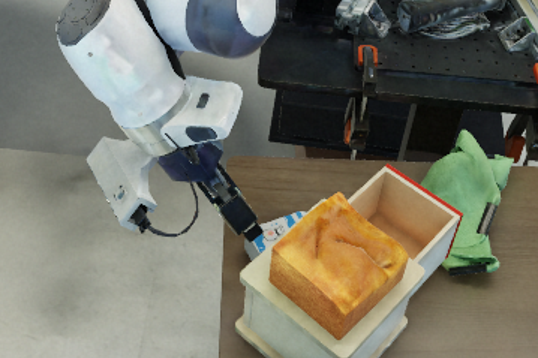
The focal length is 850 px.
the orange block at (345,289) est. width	116 mm
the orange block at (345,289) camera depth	844 mm
